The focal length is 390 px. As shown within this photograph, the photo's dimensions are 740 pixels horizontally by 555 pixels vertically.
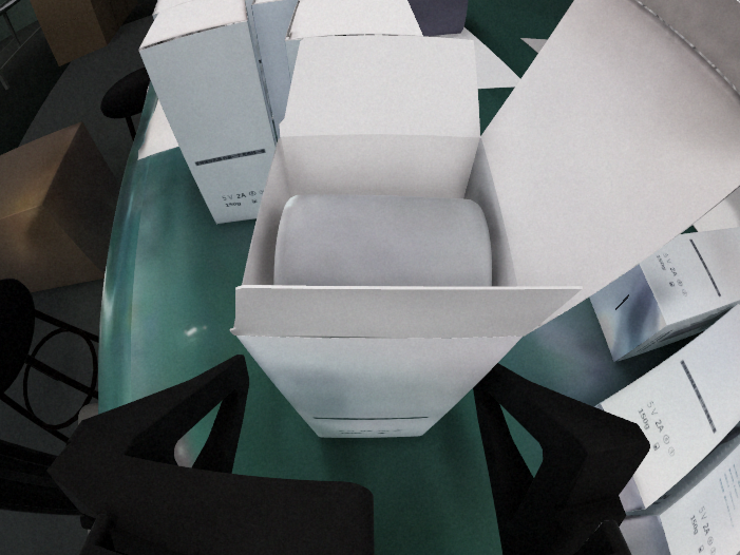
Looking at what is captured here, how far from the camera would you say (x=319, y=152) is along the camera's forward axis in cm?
12.7

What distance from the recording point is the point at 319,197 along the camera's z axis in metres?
0.114

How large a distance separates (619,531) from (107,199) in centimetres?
156.2

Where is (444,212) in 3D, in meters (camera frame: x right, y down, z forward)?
(0.022, -0.019, 0.109)

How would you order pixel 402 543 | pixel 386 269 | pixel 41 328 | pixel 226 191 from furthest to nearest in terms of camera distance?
pixel 41 328, pixel 226 191, pixel 402 543, pixel 386 269

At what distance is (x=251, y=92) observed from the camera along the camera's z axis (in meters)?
0.223

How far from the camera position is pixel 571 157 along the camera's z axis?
77 millimetres

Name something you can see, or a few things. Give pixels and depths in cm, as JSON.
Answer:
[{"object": "white box", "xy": [228, 125], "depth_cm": 24.0}]

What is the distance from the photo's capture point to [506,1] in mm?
666

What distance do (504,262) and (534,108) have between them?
44 millimetres

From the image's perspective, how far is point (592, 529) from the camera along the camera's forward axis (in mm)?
70

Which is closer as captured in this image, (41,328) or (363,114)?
(363,114)

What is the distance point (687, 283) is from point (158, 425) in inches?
12.44

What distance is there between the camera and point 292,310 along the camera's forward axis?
0.064 m

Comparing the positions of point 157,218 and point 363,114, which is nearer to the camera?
point 363,114

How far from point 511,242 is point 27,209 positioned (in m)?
1.256

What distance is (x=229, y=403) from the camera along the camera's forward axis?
5.11 inches

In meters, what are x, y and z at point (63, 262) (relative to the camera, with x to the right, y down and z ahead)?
(-1.036, -0.048, 1.021)
